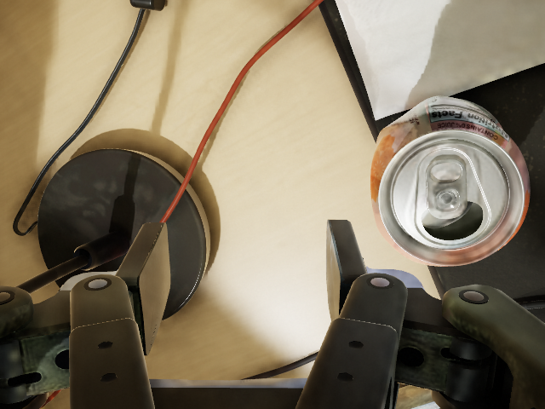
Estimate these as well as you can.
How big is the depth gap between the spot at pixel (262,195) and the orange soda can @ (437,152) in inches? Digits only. 5.8
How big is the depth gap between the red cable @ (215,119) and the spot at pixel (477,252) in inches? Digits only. 4.6
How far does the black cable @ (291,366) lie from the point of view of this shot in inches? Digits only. 15.2
